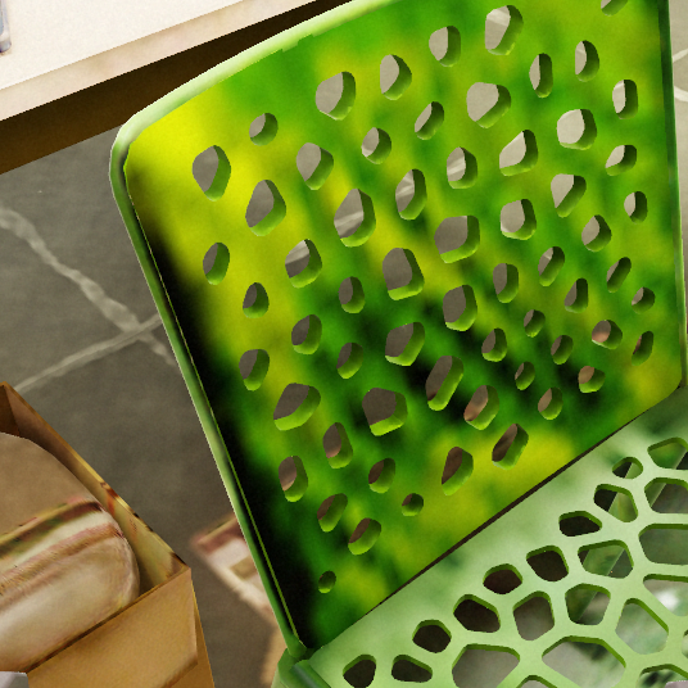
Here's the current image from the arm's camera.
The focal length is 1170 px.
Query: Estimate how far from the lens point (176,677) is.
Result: about 0.998 metres
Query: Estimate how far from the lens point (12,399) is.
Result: about 1.193 metres
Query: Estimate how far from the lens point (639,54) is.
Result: about 0.732 metres
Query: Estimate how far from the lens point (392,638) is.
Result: about 0.730 metres
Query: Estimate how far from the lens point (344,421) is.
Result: about 0.684 metres
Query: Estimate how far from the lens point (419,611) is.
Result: about 0.744 metres
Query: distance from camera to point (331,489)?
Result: about 0.691 metres
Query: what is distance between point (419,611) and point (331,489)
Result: about 0.115 metres
